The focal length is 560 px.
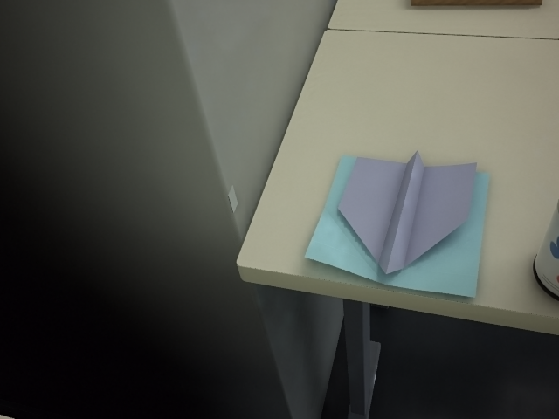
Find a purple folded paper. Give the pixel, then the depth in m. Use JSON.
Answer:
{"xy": [441, 202], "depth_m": 0.509}

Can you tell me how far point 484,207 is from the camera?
509 millimetres

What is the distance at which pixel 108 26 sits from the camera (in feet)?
1.23

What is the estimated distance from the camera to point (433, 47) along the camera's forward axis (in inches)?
26.71

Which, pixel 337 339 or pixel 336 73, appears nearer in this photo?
pixel 336 73

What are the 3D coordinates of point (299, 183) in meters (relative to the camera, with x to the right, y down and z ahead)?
(0.020, -0.026, 0.562)

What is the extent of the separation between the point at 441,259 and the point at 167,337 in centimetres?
42.7

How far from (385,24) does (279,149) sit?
0.835ft

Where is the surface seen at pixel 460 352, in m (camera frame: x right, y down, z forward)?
(0.398, 0.313, 1.237)

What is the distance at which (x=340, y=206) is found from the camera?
20.73 inches

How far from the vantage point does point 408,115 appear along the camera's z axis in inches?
23.88

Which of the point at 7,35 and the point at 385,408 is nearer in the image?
the point at 7,35

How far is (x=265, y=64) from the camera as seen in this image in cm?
53.6

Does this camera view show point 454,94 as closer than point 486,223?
No

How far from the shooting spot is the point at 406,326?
1.29m

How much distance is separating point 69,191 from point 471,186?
377 mm

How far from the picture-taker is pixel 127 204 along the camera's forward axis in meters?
0.54

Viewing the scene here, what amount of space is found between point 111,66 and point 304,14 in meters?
0.31

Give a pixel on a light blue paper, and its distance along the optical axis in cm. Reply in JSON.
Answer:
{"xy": [436, 268], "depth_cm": 47.5}
